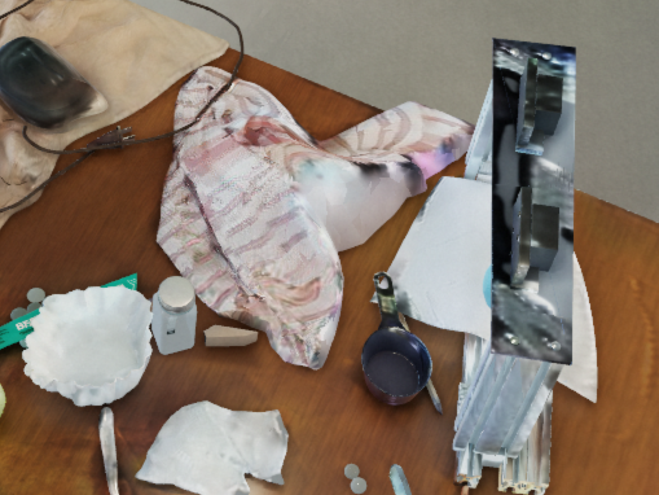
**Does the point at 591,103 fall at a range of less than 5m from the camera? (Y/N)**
Y

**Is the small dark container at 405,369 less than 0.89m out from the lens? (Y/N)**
N

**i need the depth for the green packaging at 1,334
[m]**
1.81m

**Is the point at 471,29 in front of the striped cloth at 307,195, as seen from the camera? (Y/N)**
N

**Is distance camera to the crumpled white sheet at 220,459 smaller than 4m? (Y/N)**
Y

